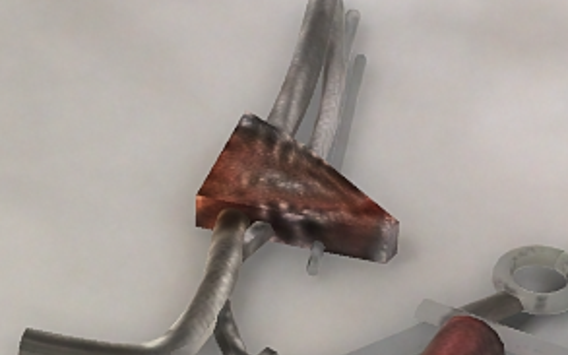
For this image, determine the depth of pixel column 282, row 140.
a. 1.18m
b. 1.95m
a
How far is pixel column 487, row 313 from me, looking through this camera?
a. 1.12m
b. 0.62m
a
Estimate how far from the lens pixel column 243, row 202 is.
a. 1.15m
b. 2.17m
a
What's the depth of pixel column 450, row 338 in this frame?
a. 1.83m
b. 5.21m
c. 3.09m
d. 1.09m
d
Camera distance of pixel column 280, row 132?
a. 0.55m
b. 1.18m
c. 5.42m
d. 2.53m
b
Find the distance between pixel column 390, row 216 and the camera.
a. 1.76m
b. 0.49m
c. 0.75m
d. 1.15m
d
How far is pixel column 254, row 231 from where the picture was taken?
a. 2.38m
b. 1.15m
b
